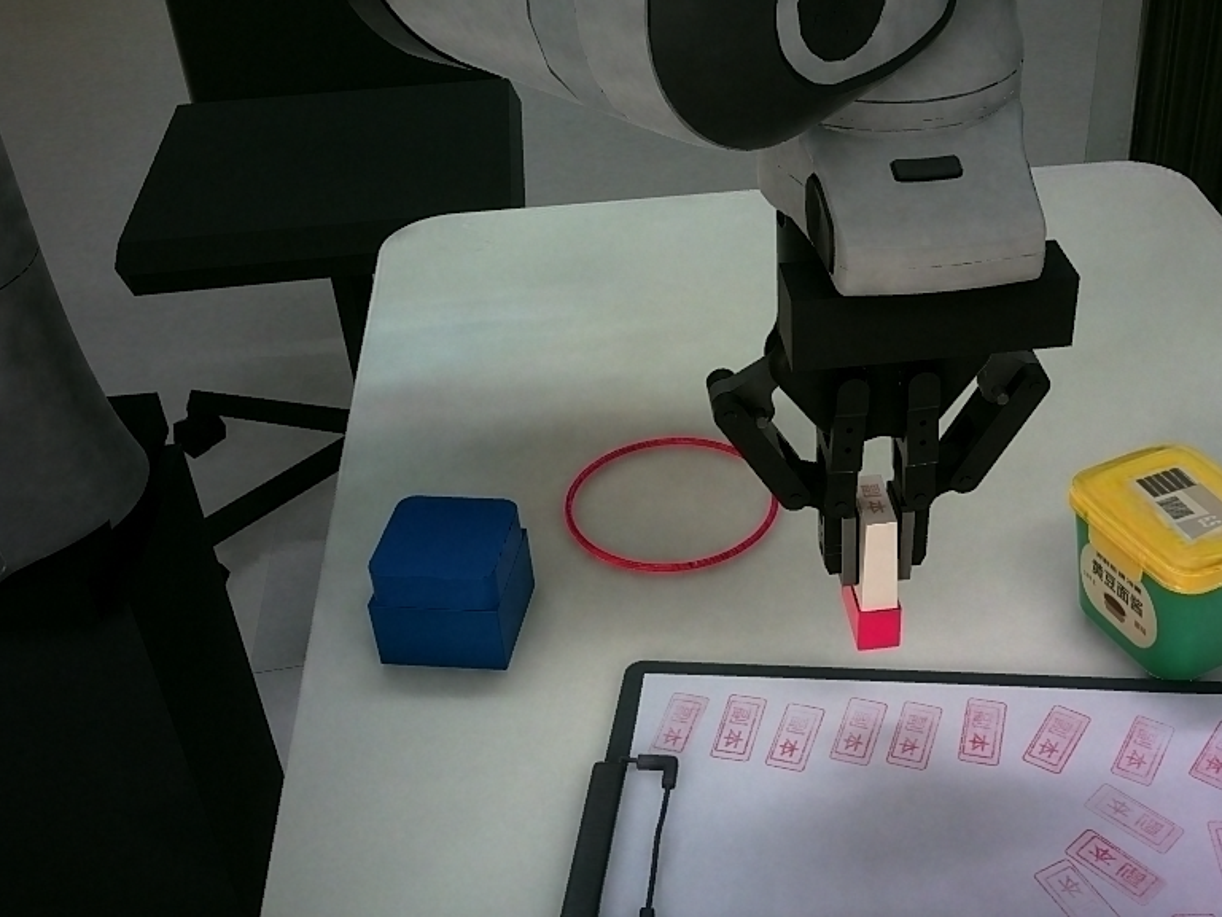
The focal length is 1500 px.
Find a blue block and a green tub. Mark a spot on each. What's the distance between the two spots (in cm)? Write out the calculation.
Blue block: pixel (449, 610), depth ≈ 69.5 cm
Green tub: pixel (1132, 613), depth ≈ 68.8 cm
Offset in the image plane ≈ 31.4 cm
Depth offset = 69.5 - 68.8 = 0.7 cm
Distance = sqrt(offset in the image plane^2 + depth offset^2) = sqrt(31.4^2 + 0.7^2) = 31.4 cm
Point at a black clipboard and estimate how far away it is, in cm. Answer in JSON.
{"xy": [583, 887], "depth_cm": 59.7}
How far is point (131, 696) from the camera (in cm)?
80.4
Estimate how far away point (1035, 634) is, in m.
0.72
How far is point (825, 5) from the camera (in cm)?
37.9
